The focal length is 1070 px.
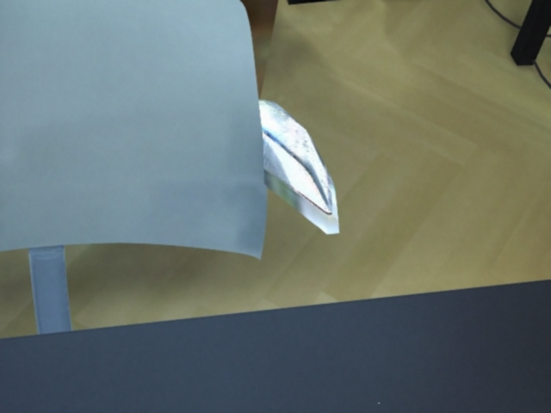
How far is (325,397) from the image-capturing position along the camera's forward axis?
34.07 inches

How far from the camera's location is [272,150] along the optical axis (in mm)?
1144

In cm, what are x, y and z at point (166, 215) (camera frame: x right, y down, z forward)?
(-12.1, 1.0, 118.6)

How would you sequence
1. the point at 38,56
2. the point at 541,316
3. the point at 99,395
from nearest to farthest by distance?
the point at 99,395 < the point at 541,316 < the point at 38,56

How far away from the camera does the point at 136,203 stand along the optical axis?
46.17 inches

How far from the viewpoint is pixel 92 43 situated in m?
1.09

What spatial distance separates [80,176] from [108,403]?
0.37 metres

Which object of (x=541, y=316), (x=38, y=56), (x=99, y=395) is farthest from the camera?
(x=38, y=56)

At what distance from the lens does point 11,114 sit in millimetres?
1089

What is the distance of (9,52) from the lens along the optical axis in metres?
1.06

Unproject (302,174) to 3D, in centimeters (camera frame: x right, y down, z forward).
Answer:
(2.8, -3.3, 110.5)

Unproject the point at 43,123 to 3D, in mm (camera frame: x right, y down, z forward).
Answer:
(-240, -86, 1105)

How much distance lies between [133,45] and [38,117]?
0.12 m

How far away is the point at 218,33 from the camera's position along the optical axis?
43.56 inches

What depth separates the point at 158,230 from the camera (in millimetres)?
1193

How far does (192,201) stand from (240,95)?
0.14 m

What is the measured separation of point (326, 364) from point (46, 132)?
0.41 m

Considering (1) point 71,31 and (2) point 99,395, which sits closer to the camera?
(2) point 99,395

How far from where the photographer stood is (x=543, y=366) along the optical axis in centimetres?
92.0

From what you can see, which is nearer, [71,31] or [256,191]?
[71,31]

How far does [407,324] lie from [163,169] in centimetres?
36.2

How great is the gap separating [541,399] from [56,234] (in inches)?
21.68

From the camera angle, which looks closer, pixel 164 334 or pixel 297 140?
pixel 164 334
